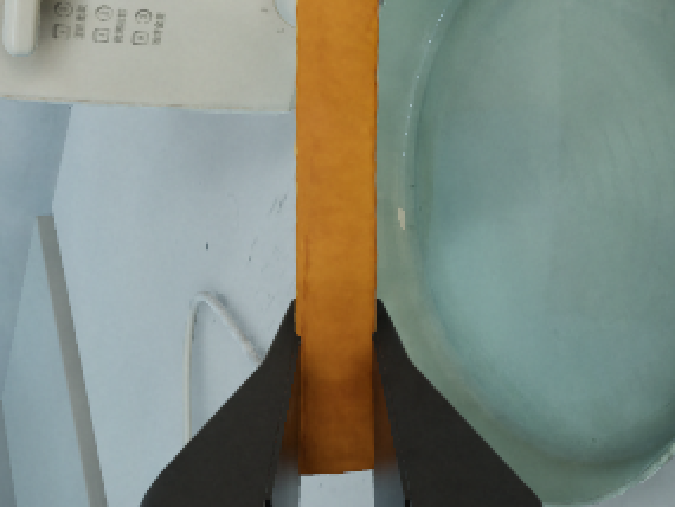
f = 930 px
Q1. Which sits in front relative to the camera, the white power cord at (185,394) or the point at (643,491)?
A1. the point at (643,491)

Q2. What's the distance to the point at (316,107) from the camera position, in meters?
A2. 0.189 m

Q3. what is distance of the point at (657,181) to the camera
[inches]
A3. 9.6 in

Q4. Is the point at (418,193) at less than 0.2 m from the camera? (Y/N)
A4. N

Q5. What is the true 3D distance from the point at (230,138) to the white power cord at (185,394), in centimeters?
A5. 17.6 cm

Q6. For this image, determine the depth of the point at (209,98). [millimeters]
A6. 338 mm

